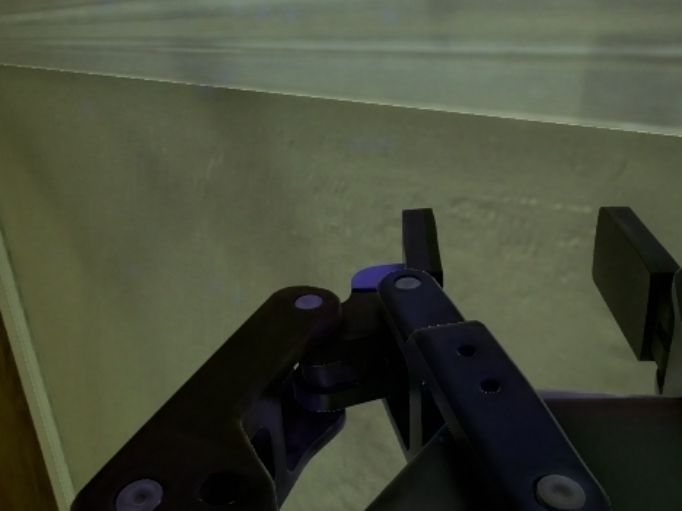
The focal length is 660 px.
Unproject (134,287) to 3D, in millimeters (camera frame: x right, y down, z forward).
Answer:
(-188, 29, 624)

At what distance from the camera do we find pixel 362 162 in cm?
31.0

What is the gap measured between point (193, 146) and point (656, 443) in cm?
39.4

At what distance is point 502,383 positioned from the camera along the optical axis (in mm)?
89

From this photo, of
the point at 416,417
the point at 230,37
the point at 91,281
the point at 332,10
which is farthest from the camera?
the point at 91,281

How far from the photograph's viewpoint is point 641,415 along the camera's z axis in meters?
0.09

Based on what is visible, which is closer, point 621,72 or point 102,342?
point 621,72

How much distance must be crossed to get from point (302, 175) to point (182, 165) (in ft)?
0.47

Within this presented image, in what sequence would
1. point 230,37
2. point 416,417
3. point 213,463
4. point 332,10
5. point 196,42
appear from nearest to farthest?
point 213,463, point 416,417, point 332,10, point 230,37, point 196,42

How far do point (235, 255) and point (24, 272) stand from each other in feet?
2.19

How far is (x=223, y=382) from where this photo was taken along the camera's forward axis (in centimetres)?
10.0

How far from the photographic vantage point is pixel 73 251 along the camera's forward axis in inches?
29.46

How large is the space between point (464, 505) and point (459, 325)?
0.098 feet

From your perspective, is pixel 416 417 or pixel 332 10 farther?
pixel 332 10

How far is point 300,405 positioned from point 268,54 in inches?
8.97

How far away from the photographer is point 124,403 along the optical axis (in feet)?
2.54

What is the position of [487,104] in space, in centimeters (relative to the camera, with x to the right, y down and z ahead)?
(5.0, -5.2, 22.3)

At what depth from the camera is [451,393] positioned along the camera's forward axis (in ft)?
0.29

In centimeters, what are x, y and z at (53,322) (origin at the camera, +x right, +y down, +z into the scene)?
(-39.0, 9.0, 93.7)

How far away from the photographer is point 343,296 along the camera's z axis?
0.36m

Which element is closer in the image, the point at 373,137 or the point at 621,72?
the point at 621,72

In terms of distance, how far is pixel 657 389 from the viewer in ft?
0.42
